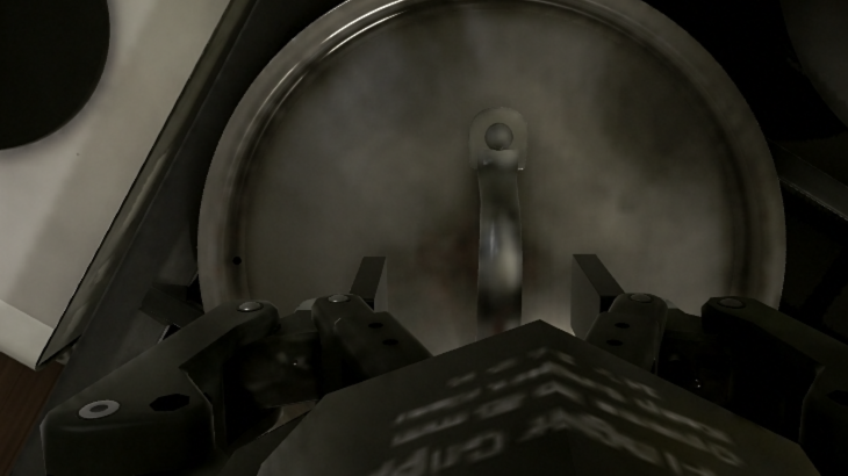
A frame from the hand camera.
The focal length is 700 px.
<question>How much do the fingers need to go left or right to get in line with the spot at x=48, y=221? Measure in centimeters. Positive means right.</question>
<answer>-16.8</answer>
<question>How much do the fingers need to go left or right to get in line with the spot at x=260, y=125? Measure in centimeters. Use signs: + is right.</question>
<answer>-7.1</answer>
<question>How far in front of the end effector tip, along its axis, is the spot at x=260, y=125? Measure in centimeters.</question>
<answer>3.5</answer>
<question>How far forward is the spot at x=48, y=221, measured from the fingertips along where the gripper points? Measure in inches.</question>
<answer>2.9</answer>
